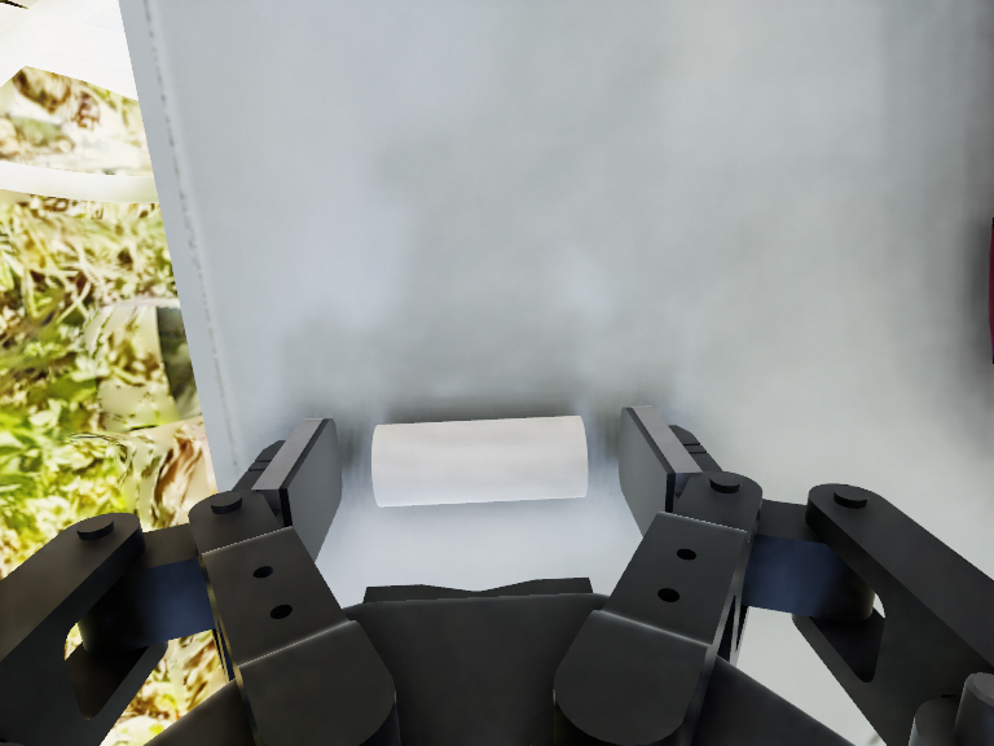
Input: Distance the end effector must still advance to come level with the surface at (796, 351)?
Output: Looks like 0.5 cm.
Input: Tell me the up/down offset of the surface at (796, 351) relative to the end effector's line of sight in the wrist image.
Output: You need 2.2 cm up.
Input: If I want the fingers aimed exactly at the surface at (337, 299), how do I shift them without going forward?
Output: Adjust 3.3 cm to the left and 3.6 cm up.
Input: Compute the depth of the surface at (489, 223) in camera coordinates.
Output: The surface at (489, 223) sits about 14.1 cm away.
